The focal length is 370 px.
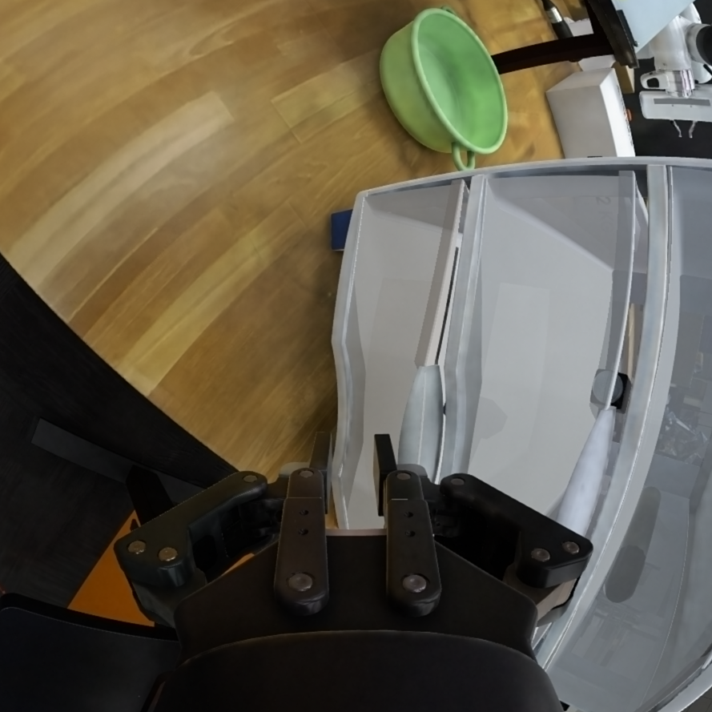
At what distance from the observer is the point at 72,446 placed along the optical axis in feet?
2.17

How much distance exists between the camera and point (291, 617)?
2.57 inches

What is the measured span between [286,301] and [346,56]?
0.728 ft

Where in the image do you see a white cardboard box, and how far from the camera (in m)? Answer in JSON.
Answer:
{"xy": [581, 98], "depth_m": 0.476}

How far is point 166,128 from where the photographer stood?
0.18 m

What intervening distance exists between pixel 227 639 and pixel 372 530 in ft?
0.17

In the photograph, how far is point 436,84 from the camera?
32.2 cm

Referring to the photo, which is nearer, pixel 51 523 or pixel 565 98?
pixel 565 98

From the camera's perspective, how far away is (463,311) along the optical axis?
0.490 ft

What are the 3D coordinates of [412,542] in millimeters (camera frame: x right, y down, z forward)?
(14, 46, 84)

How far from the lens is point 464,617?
64mm

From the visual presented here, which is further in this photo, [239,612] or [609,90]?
[609,90]

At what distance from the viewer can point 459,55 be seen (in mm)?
306

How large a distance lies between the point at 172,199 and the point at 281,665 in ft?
0.75

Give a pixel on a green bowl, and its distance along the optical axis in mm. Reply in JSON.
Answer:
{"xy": [436, 96], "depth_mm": 325}

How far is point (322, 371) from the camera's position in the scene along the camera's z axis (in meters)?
0.29

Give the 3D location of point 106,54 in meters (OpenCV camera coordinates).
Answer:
(-0.149, -0.185, 0.137)

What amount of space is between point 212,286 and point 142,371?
6.8cm

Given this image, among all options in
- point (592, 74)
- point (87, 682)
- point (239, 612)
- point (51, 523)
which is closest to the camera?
point (239, 612)
